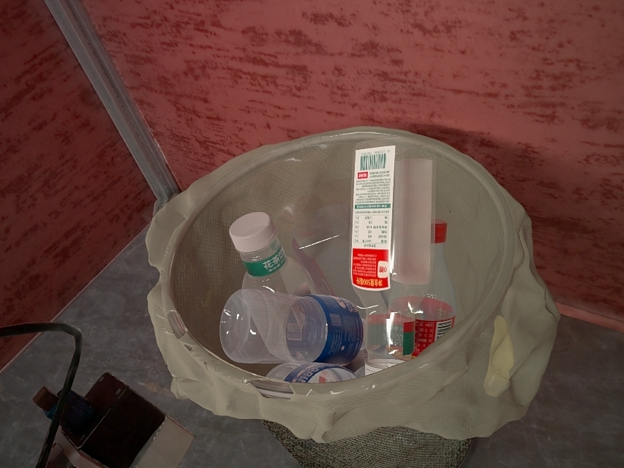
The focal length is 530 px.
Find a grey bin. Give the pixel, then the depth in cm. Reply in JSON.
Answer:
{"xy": [284, 439], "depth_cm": 43.6}

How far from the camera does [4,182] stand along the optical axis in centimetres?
76.3

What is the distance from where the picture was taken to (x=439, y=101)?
21.23 inches

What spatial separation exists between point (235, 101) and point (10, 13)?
0.322 m

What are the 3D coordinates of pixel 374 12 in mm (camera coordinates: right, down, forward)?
(59, -210, 506)

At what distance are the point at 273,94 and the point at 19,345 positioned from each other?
0.574 meters

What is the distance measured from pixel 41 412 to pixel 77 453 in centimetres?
56.7

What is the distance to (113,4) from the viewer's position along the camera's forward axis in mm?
724

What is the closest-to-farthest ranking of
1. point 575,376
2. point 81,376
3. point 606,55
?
point 606,55, point 575,376, point 81,376

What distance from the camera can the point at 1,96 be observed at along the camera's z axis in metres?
0.731

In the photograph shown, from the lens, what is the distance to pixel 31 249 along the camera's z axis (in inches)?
32.38

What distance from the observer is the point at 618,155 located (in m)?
0.477

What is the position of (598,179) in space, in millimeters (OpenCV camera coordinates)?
(271, -52, 506)

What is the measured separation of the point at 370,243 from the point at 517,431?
0.284m

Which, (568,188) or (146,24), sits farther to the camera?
(146,24)

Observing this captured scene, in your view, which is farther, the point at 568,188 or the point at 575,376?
the point at 575,376

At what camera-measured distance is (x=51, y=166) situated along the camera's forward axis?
2.679 ft

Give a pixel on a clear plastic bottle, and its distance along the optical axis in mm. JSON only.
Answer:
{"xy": [299, 333], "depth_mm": 443}

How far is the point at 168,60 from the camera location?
74.3 centimetres
